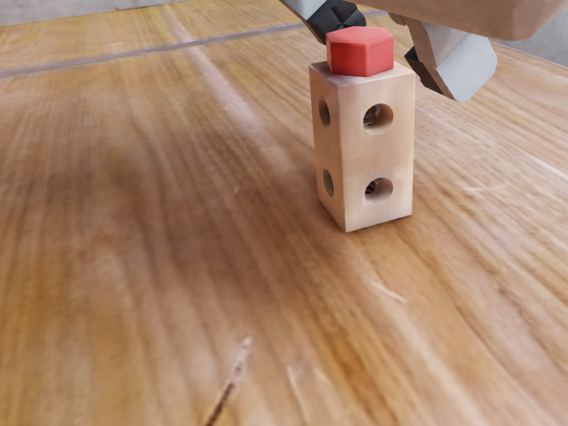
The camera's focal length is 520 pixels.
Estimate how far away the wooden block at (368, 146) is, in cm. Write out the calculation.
True span ≈ 4.0 cm
Edge pixels: (314, 146), (413, 146)
Span in the image = 413 - 314 = 99 px
Depth = focal length × true span / span in the image = 520 × 4.0 / 99 = 21.0 cm
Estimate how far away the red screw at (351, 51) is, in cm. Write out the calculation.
True span ≈ 2.4 cm
Edge pixels: (326, 51), (393, 51)
Span in the image = 393 - 326 = 67 px
Depth = focal length × true span / span in the image = 520 × 2.4 / 67 = 18.6 cm
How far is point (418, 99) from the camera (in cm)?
31.9
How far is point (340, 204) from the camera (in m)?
0.20
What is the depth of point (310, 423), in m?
0.13
